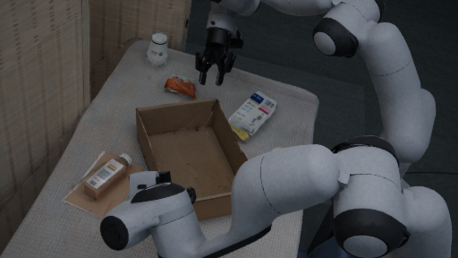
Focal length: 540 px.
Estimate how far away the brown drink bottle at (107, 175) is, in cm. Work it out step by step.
True size ~ 15.3 cm
Edge pixels: (86, 195), (126, 159)
Apparent size = sqrt((126 - 86)**2 + (195 - 159)**2) = 54 px
Depth = focal length * true size / apparent size = 540 * 15.3 / 54 = 153.0 cm
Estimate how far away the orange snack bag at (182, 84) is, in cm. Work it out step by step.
True size ~ 10.5 cm
Edge pixels: (167, 79), (195, 89)
Apparent size = sqrt((195 - 167)**2 + (89 - 79)**2) = 30 px
Depth = focal length * true size / apparent size = 540 * 10.5 / 30 = 189.0 cm
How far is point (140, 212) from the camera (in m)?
1.04
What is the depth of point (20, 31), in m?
1.32
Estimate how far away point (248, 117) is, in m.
1.80
